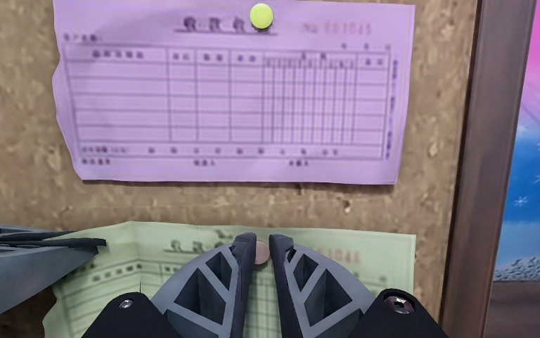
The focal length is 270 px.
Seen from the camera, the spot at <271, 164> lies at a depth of 5.4 inches.
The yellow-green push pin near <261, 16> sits 4.8 inches from the camera.
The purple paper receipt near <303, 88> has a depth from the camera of 5.2 inches.
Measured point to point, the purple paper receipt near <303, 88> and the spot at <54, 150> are 5.0 inches apart.
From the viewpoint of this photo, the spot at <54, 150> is 5.2 inches away.
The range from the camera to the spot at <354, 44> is 5.1 inches.
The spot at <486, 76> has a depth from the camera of 5.2 inches.
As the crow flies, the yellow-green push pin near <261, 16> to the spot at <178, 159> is 3.1 inches.
